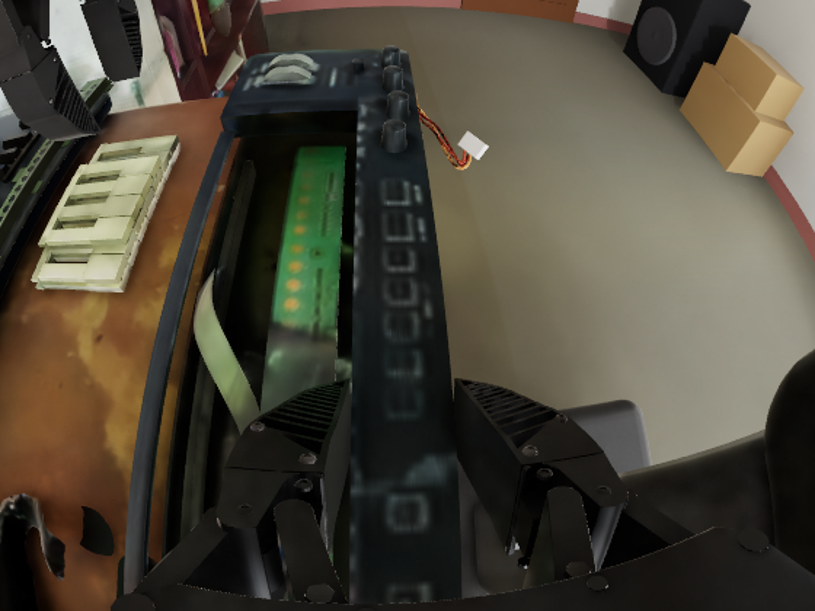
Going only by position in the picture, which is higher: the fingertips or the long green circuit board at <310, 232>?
the long green circuit board at <310, 232>
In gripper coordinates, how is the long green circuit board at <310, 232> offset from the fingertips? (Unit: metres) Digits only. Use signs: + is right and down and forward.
[-0.046, -0.067, 0.099]
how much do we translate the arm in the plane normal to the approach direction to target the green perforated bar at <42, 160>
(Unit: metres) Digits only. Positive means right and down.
[-0.301, -0.140]
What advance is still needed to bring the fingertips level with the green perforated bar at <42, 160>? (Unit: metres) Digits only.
0.139
